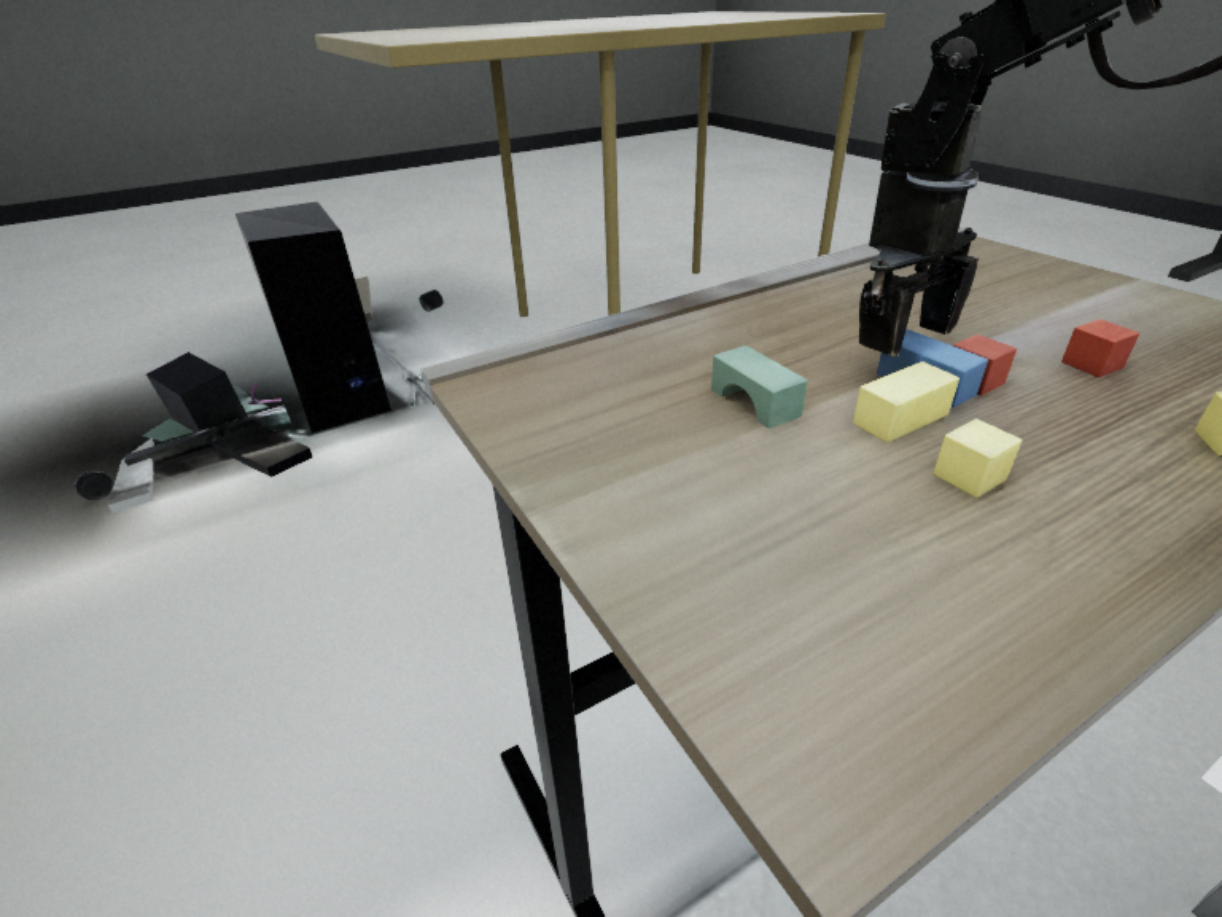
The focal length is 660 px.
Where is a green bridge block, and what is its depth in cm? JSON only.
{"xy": [769, 390], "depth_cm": 41.4}
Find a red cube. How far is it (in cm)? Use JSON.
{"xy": [998, 371], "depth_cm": 44.9}
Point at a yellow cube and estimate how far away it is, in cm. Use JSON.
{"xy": [966, 468], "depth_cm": 36.2}
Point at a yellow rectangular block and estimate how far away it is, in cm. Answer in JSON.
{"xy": [926, 394], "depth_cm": 40.6}
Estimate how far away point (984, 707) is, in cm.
26.0
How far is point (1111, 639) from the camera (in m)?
0.285
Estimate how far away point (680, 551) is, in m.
0.337
